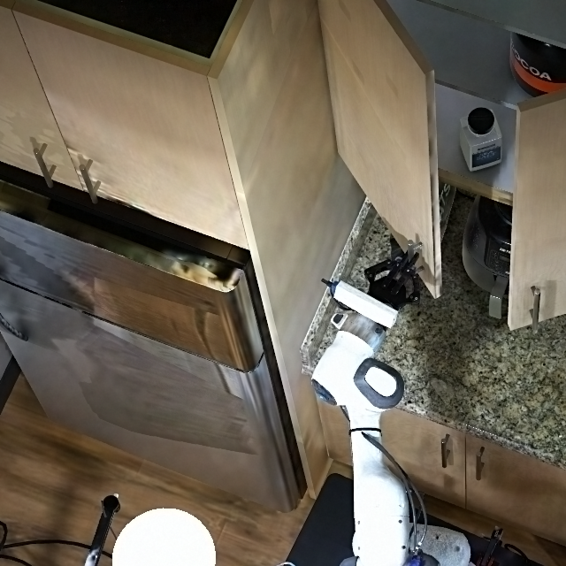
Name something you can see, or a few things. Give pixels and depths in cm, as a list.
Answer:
- air fryer (489, 278): 517.8 cm
- fridge door (51, 234): 459.1 cm
- white container (471, 147): 459.1 cm
- cabinet door (397, 72): 388.8 cm

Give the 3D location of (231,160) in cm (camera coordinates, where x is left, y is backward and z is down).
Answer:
(9.5, -404.5, -22.4)

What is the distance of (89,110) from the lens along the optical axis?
161.37 inches

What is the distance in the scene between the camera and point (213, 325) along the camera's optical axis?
4705 mm

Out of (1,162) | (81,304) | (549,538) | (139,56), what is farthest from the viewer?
(549,538)

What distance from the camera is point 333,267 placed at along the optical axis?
17.148 feet

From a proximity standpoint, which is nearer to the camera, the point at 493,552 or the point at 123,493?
the point at 493,552

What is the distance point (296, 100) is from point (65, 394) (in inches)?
68.01

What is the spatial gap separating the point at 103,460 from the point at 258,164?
216.8 cm

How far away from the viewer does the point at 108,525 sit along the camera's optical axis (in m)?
4.732

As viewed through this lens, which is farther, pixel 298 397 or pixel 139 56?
pixel 298 397

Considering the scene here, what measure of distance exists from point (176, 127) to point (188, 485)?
2.302m

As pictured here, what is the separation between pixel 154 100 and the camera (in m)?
3.929

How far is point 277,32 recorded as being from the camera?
400.0 cm

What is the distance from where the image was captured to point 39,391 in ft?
19.337

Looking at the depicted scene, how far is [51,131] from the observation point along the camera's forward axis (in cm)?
428.3

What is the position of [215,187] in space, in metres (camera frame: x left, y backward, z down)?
(0.129, -4.205, -0.181)

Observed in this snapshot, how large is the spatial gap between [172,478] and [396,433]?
0.856 metres
